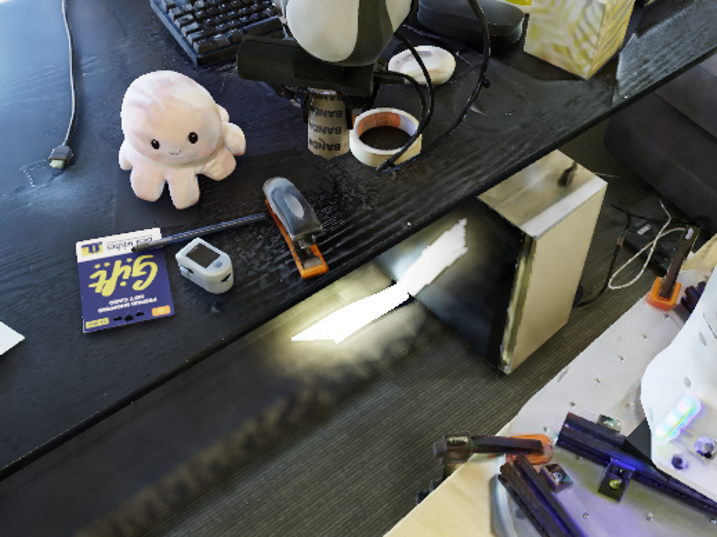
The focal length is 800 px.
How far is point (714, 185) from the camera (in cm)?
187.6
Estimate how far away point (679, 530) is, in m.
0.71
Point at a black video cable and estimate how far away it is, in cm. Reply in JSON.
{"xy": [62, 158], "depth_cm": 99.8}
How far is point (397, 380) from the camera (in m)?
1.68
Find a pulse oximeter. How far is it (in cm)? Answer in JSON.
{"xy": [195, 260], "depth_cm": 87.5}
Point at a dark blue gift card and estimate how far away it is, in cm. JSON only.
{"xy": [111, 297], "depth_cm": 87.4}
